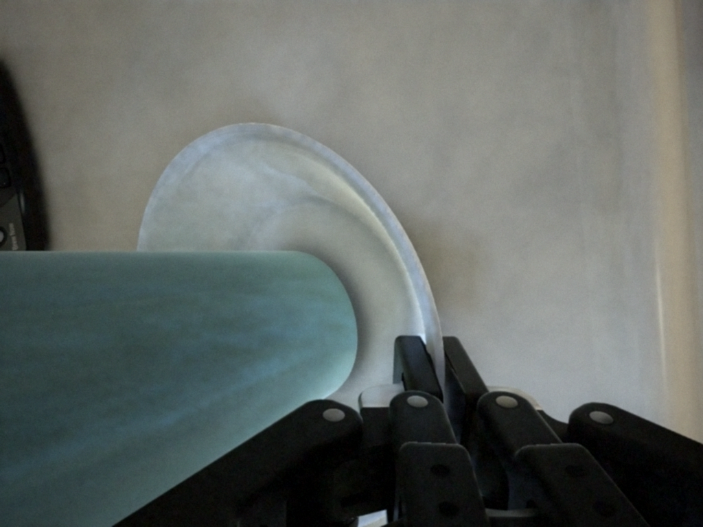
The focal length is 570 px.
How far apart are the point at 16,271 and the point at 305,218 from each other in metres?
0.102

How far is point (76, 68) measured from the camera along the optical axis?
30.8cm

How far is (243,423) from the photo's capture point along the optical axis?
0.155 m

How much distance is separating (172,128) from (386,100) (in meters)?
0.120

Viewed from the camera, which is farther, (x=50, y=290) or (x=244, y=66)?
(x=244, y=66)

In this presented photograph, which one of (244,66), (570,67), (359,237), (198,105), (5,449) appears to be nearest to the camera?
(5,449)

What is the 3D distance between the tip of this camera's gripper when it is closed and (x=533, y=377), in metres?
0.051

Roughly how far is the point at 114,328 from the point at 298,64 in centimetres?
13.7

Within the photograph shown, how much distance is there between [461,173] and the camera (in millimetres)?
196

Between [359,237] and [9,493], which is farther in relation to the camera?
[359,237]

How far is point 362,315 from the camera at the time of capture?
7.95 inches

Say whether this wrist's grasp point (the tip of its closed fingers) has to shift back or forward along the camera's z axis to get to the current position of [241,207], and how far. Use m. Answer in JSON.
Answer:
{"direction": "forward", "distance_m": 0.049}

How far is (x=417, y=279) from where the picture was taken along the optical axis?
148mm

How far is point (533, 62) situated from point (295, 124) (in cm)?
9.7

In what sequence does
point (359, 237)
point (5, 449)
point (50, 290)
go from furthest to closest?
point (359, 237) → point (50, 290) → point (5, 449)

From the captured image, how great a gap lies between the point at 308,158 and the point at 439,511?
0.111 metres

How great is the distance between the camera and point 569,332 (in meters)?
0.187

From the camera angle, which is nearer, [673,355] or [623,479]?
[623,479]

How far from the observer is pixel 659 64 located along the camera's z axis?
15.9 centimetres

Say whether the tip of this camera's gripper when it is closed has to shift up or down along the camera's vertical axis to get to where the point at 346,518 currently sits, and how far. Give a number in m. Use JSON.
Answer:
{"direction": "down", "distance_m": 0.020}

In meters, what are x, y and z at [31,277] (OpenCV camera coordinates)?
(-0.070, 0.003, 0.126)

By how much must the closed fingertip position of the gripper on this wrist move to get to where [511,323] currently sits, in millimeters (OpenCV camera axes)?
(34, -11, 29)

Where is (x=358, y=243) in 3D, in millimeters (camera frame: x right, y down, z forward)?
(2, -7, 197)

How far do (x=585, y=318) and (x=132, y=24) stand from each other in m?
0.241

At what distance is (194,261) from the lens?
0.163 m

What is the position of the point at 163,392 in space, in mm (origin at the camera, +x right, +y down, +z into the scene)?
(-43, 30, 132)

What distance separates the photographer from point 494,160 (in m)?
0.188
